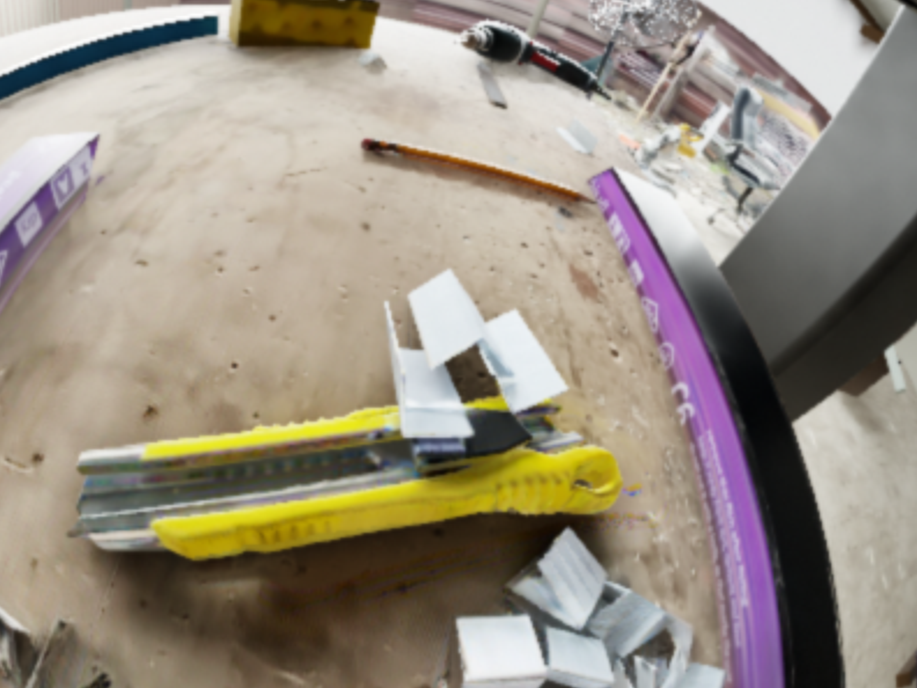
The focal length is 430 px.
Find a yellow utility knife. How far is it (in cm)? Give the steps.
Location: (251, 482)
Opposite edges: (333, 419), (347, 536)
Size in pixels = √((347 - 333)² + (536 - 419)²) = 118 px
True size ≈ 2.9 cm
Distance from the camera = focal length · true size / size in pixels = 430 · 2.9 / 118 = 10.6 cm
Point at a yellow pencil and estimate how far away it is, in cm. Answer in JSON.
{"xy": [503, 172], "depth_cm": 23.2}
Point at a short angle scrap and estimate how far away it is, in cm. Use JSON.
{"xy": [635, 628], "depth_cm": 10.2}
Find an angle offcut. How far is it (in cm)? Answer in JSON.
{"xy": [515, 334], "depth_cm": 14.5}
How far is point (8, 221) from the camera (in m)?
0.101
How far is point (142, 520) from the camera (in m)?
0.083
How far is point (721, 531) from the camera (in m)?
0.132
